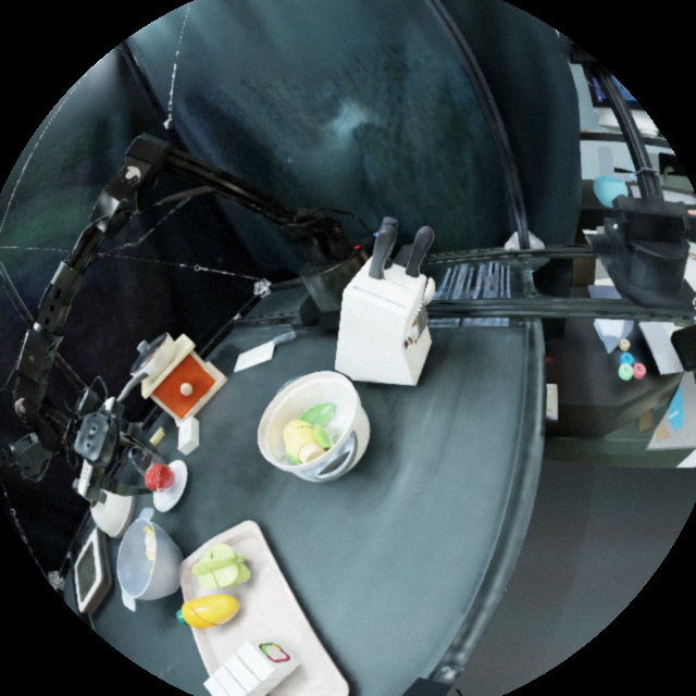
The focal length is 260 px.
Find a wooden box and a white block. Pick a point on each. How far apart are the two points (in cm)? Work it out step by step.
Wooden box: pixel (187, 371), depth ≈ 45.1 cm
White block: pixel (384, 324), depth ≈ 24.4 cm
Offset in the image plane ≈ 35.8 cm
Depth offset = 45.1 - 24.4 = 20.7 cm
Total distance = √(offset in the image plane² + depth offset²) = √(35.8² + 20.7²) = 41.4 cm
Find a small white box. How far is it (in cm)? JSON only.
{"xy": [186, 431], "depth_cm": 39.5}
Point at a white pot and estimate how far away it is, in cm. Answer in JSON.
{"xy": [352, 424], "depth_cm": 22.5}
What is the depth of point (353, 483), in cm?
23.7
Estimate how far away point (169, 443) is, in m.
0.431
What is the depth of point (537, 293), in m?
0.307
